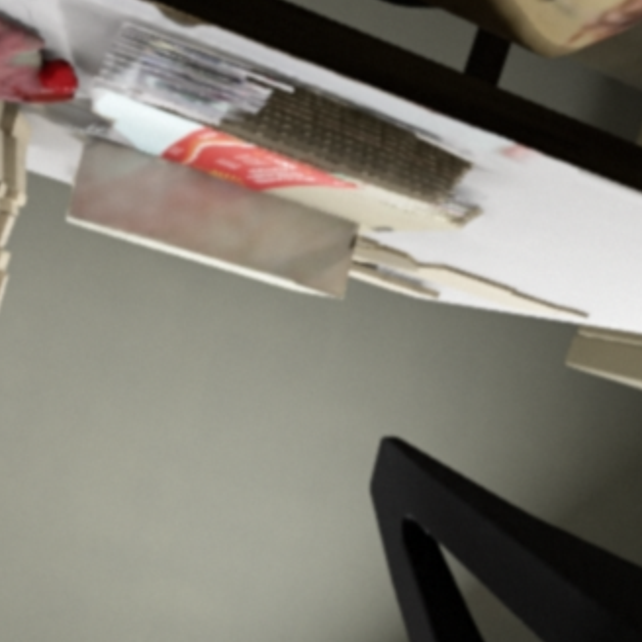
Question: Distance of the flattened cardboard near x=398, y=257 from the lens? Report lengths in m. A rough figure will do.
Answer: 0.83 metres

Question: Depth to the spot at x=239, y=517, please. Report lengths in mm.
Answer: 1865 millimetres

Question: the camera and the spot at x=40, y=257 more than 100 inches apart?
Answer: Nope

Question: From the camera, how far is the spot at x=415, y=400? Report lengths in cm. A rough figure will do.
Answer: 206 centimetres

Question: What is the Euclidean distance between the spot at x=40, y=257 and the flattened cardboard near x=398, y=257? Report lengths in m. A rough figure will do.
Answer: 1.11 metres

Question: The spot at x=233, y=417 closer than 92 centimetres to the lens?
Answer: Nope

